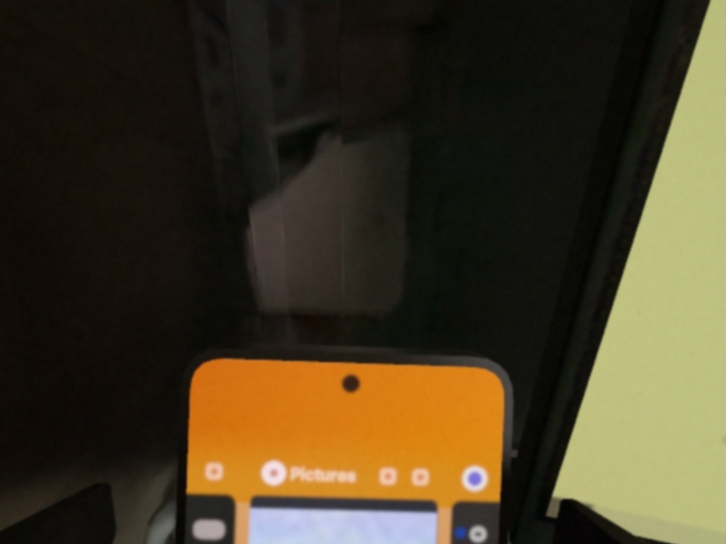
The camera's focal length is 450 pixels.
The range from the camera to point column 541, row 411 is 13.3 cm.
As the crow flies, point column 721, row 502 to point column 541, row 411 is 5.3 cm.
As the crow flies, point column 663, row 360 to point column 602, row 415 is 2.2 cm.
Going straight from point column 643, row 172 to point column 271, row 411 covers 9.8 cm.
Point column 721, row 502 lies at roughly 12.7 cm from the camera.
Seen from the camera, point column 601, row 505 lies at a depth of 13.6 cm.
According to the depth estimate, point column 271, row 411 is 10.5 cm from the camera.
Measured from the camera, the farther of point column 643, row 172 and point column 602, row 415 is point column 602, row 415.
